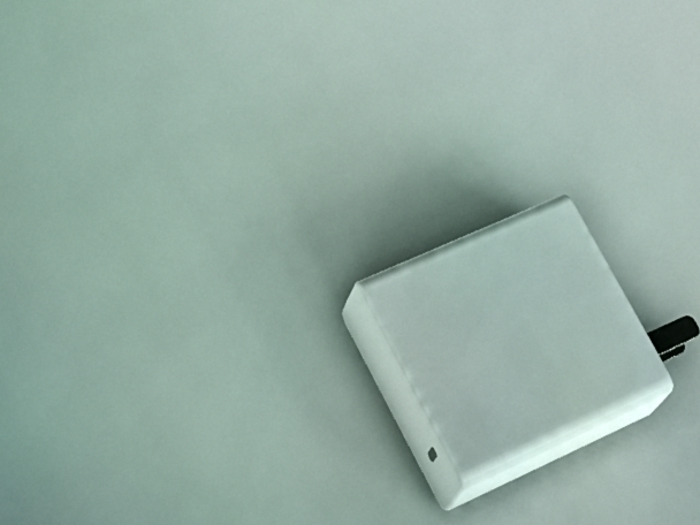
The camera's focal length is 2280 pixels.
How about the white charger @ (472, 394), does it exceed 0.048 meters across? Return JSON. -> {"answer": true}
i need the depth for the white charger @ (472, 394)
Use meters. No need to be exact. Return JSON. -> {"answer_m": 0.56}
